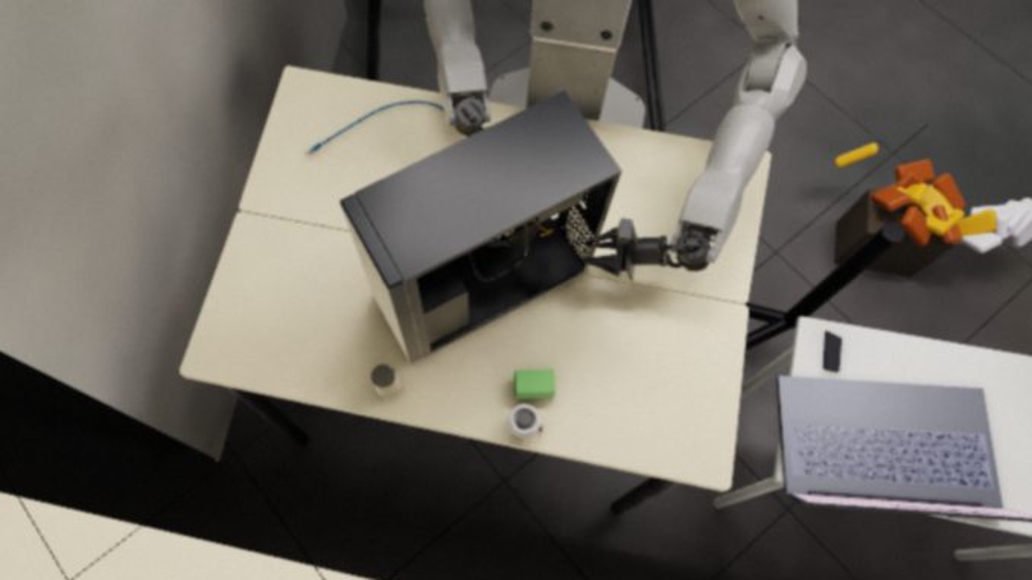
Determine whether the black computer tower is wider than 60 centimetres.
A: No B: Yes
A
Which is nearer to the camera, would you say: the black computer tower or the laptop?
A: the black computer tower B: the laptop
A
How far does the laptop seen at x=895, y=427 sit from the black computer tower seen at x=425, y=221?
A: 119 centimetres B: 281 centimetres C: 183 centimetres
A
